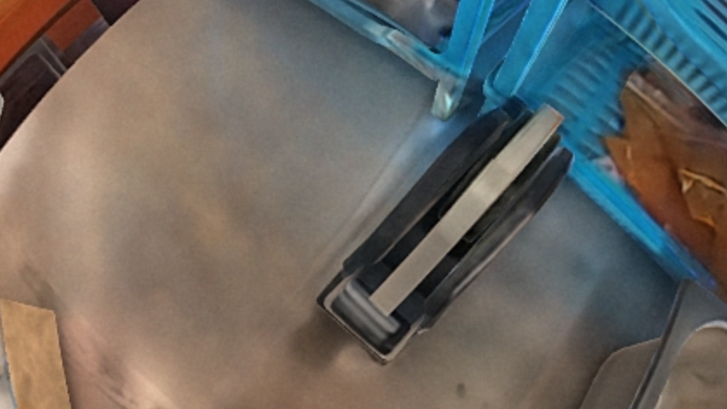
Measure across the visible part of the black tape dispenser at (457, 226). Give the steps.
Actual size ≈ 5.7 cm
Opposite edges: (413, 186), (494, 259)
Size in the image = √((494 - 413)² + (259 - 186)²) = 109 px
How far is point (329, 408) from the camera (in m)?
0.264
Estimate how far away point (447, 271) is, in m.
0.247
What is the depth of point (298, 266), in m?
0.286
